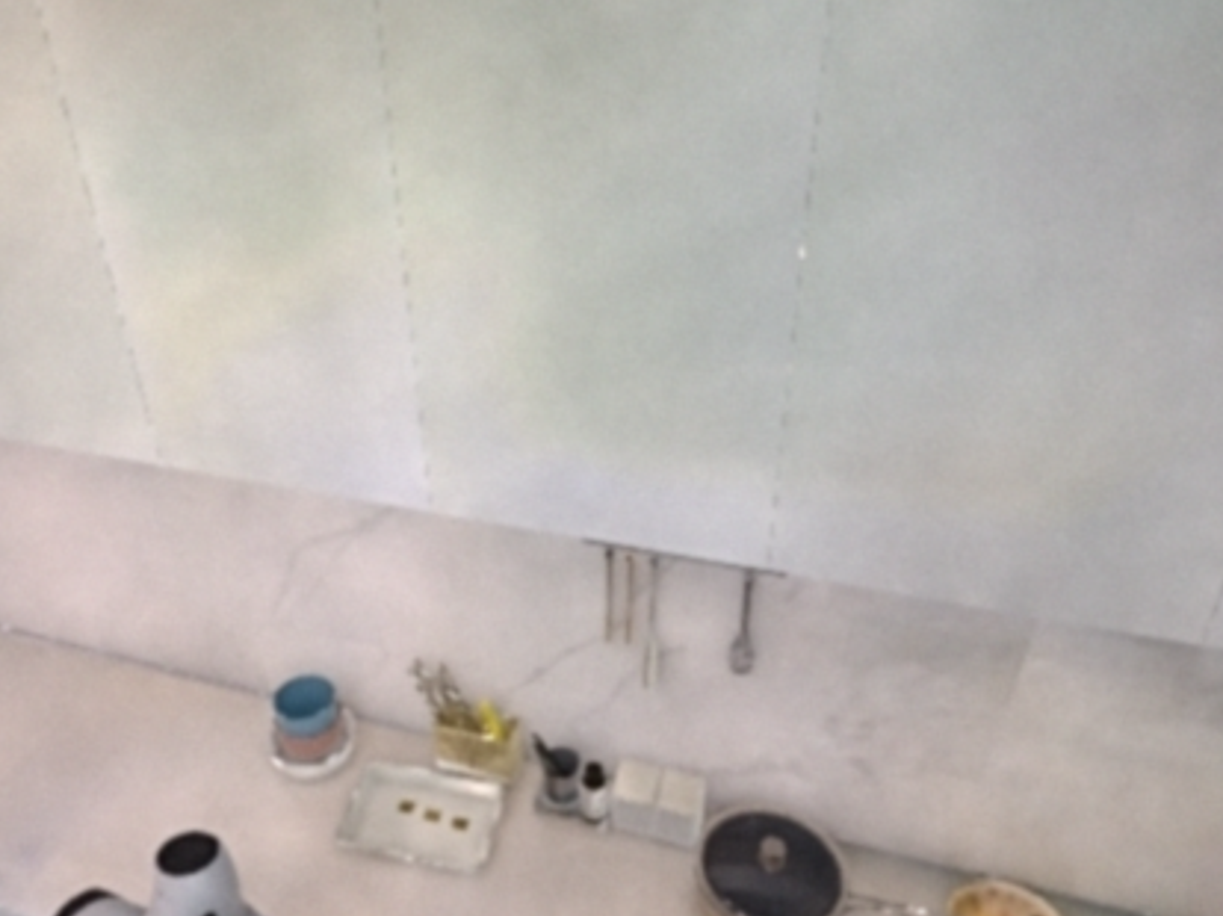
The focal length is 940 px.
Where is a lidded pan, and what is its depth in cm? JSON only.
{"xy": [766, 849], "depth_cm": 162.5}
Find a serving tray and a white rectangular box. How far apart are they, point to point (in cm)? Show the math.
Serving tray: at (471, 808), depth ~ 189.3 cm
White rectangular box: at (651, 793), depth ~ 178.1 cm
Gap in the image plane ~ 35.5 cm
Depth gap = 189.3 - 178.1 = 11.2 cm
Total distance = sqrt(gap in the image plane**2 + depth gap**2) = sqrt(35.5**2 + 11.2**2) = 37.2 cm
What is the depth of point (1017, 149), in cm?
79.0
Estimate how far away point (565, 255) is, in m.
0.98
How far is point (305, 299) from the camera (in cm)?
111.7
